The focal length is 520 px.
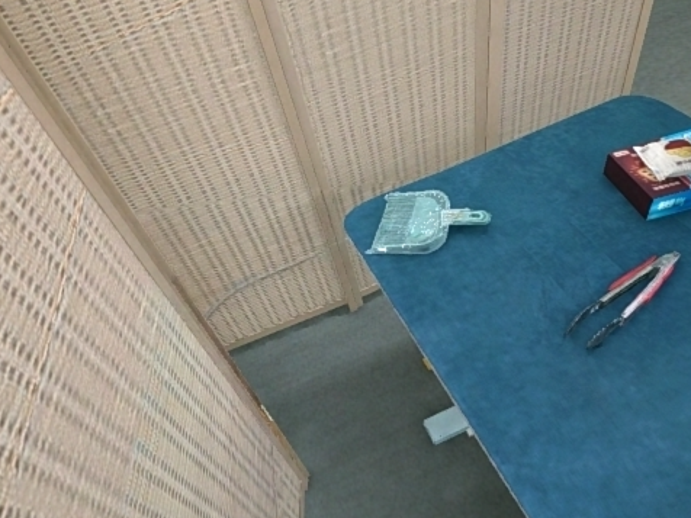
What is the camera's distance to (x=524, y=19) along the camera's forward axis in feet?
4.405

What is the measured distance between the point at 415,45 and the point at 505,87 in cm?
34.0

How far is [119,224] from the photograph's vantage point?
0.670 metres

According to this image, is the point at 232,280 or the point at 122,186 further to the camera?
the point at 232,280

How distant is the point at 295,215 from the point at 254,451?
0.650 m

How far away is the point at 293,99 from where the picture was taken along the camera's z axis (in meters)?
1.209

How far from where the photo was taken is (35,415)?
0.466 metres

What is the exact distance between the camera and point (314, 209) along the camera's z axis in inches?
57.25

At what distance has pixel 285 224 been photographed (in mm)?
1454

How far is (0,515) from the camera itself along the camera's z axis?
0.408 m

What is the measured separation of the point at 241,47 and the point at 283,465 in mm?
946

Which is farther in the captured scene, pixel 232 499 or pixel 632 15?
pixel 632 15

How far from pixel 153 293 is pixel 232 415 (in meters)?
0.338

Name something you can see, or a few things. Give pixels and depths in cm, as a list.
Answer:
- light green dustpan [410,228]: 94.1 cm
- white packaged snack [664,166]: 87.5 cm

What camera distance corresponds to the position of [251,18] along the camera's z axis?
106.1 centimetres

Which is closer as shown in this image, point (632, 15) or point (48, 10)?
point (48, 10)

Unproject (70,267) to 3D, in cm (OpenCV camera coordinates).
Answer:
(-29.5, 1.0, 55.5)

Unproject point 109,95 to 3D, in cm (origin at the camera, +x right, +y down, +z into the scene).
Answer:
(-48.0, -33.2, 106.7)
